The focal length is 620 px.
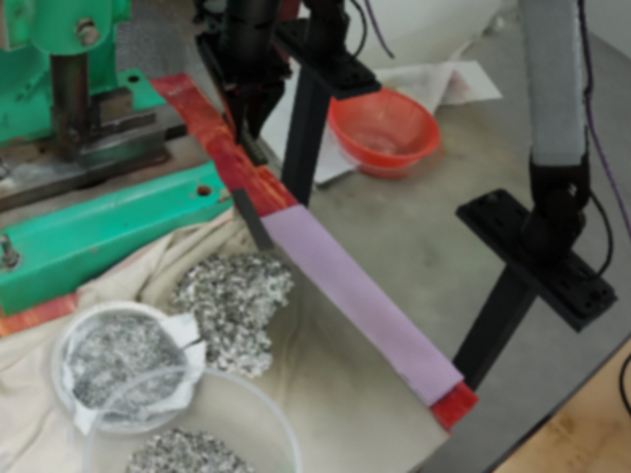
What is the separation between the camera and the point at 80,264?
0.549m

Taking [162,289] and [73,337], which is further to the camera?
[162,289]

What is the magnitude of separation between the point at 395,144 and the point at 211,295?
1.438 m

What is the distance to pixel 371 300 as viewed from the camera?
61.4cm

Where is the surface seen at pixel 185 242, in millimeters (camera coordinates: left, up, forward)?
(129, -7, 606)

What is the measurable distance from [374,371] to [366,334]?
0.042 meters

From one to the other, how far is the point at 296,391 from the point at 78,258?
0.229m

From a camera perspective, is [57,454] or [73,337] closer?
[57,454]

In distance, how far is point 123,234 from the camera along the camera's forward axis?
0.565 meters

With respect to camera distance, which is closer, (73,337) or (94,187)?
(73,337)

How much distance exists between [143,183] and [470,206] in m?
0.377

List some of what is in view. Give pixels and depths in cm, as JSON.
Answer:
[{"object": "clear plastic tub", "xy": [240, 425], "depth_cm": 47.8}, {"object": "white bowl", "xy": [80, 328], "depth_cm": 51.7}, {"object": "purple checked mat", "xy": [298, 234], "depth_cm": 66.1}]

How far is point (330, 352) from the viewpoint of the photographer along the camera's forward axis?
22.23 inches

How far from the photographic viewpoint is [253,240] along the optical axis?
0.645 metres

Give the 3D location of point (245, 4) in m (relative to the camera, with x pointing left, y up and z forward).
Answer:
(0.075, 0.228, 0.587)

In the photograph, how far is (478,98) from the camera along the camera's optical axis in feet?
7.682

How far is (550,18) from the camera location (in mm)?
490

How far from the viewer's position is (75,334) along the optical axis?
513 millimetres
